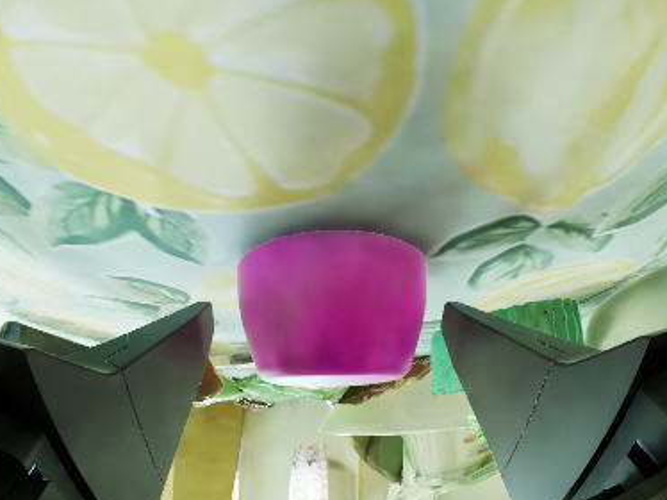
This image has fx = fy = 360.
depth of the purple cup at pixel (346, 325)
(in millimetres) 80mm
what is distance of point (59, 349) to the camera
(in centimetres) 20.8cm
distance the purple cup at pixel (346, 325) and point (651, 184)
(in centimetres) 9.4cm
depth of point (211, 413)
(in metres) 0.484m
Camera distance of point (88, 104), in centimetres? 4.6cm
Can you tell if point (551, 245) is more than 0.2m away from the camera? No
